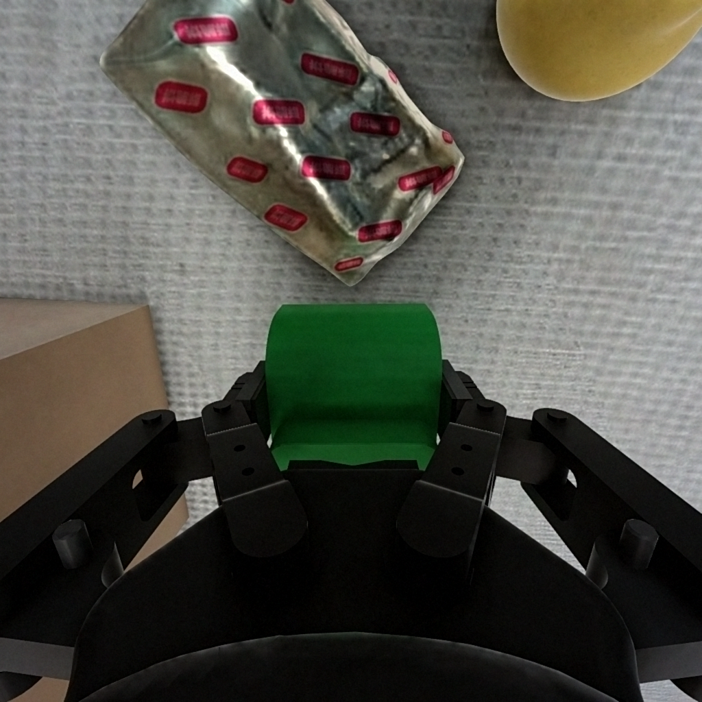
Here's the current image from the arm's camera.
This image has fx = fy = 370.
Up or down in the image to point at the silver snack packet at (x=214, y=84)?
up

How far ahead of your fingertips is the silver snack packet at (x=214, y=84), counting only the way the gripper faces, in mm? Just the number.
36

Which way must you shift to be aligned with the silver snack packet at (x=214, y=84): left or right?
left

